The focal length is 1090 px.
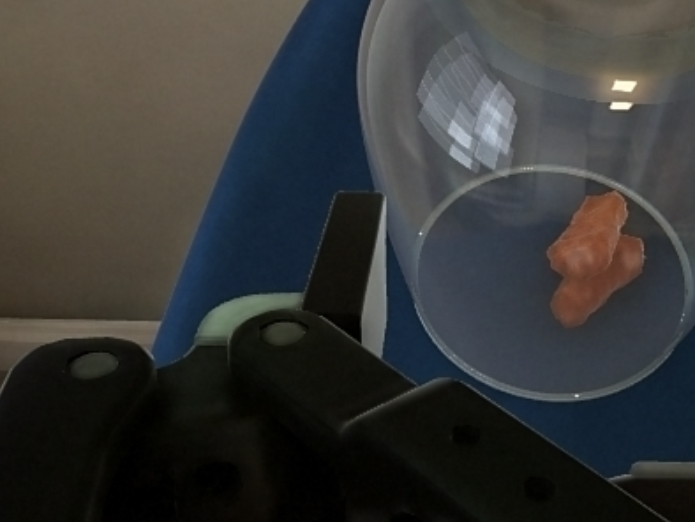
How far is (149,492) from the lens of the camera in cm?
11.7

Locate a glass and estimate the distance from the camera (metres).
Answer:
(540, 78), 0.172 metres

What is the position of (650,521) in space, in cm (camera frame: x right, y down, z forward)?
(2.3, 2.0, 8.4)

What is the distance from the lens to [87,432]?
0.341 ft

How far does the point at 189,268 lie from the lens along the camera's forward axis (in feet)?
0.932

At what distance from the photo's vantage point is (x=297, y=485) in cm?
12.0

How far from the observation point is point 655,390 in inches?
9.85

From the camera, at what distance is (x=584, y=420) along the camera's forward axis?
247mm

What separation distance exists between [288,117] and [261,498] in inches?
7.80

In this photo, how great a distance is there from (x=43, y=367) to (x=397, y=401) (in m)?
0.037

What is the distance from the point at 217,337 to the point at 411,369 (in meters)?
0.133

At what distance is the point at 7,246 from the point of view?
3.838 feet

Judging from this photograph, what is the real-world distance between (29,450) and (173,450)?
17mm

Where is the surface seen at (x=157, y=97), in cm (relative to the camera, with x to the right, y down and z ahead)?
(-16.3, -14.2, 96.6)

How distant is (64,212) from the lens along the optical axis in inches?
43.86
